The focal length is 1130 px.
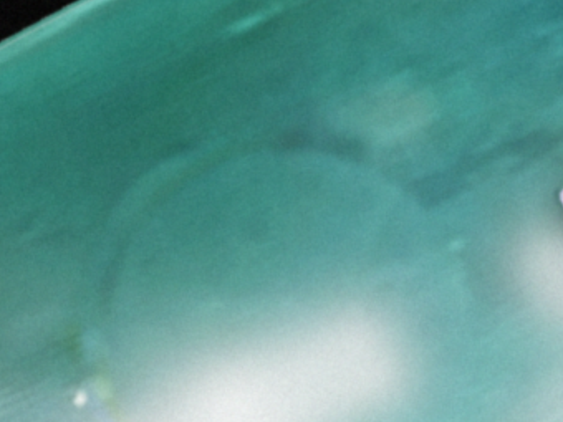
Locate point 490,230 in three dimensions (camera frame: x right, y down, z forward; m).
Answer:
(0.036, 0.004, 0.202)

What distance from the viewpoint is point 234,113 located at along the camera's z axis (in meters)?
0.211

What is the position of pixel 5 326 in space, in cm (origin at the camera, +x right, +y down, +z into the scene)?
(-5.4, 2.2, 21.5)

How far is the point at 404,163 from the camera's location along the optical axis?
0.205 meters

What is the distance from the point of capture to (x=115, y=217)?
214 millimetres

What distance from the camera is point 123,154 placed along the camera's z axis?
0.214 m

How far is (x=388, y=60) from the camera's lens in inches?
8.16

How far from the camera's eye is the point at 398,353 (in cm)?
20.3

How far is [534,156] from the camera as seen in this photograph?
0.202 meters

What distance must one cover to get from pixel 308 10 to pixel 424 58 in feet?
0.075

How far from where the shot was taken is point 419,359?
0.202m

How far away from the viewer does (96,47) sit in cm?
21.7

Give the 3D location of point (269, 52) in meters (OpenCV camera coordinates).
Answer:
(-0.002, -0.029, 0.211)
